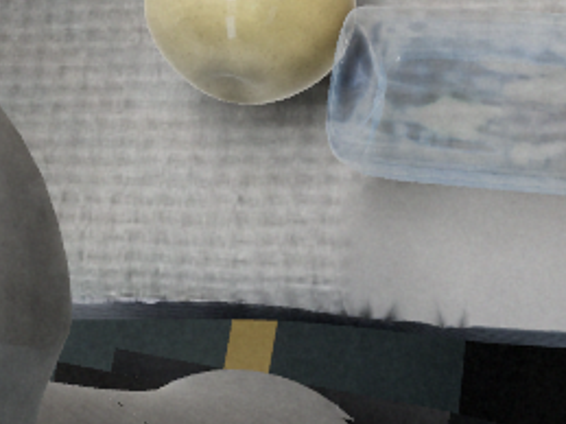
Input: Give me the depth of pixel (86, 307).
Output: 62.8 centimetres
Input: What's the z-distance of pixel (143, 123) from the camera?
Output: 61.6 centimetres
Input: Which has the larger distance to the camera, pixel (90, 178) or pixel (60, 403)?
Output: pixel (90, 178)
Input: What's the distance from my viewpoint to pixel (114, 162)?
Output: 61.7 centimetres
